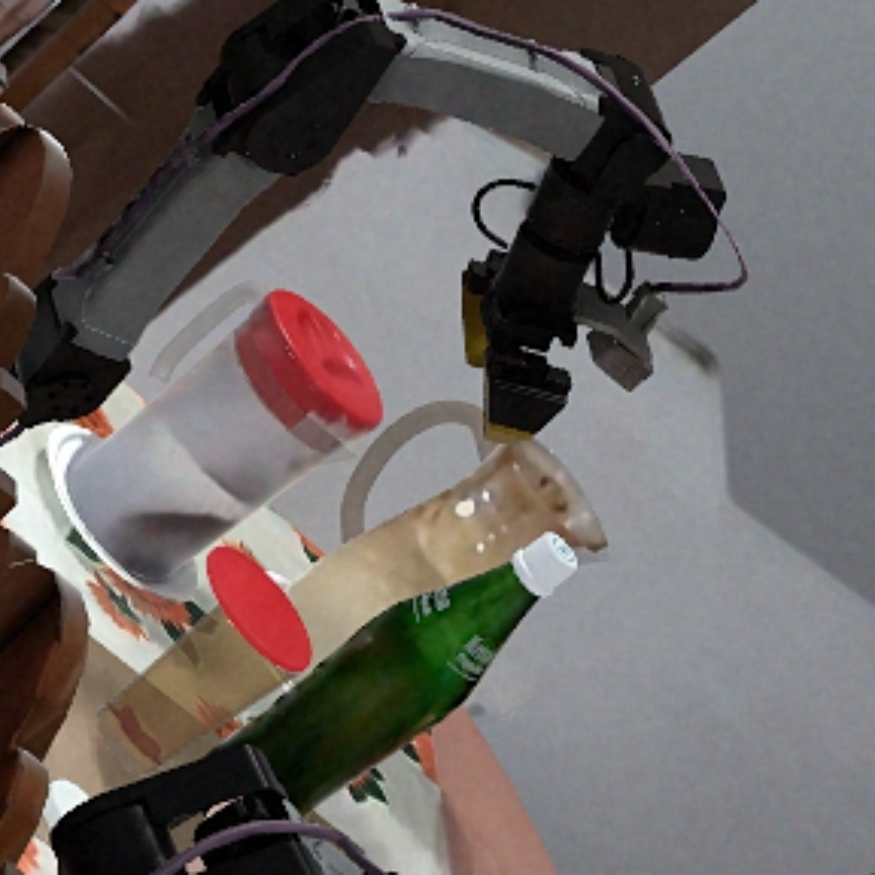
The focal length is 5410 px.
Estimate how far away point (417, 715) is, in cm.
373.8
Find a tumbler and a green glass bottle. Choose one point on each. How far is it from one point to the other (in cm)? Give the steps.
Tumbler: pixel (223, 663), depth ≈ 369.9 cm
Green glass bottle: pixel (435, 642), depth ≈ 372.0 cm
Gap across the image ≈ 14.7 cm
Depth gap = 372.0 - 369.9 = 2.1 cm
Distance = sqrt(gap across the image^2 + depth gap^2) = sqrt(14.7^2 + 2.1^2) = 14.8 cm
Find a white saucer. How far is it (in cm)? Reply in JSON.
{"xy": [74, 439], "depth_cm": 401.1}
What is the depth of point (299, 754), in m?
3.763
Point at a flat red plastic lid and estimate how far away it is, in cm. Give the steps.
Pixel: (232, 575)
Opposite edges: (206, 555), (309, 659)
Span in the image = sqrt((309 - 206)^2 + (659 - 555)^2) = 146 px
Real span ≈ 10.5 cm
Depth = focal length * real span / span in the image = 5410 * 10.5 / 146 = 389.1 cm
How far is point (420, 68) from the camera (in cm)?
363.5
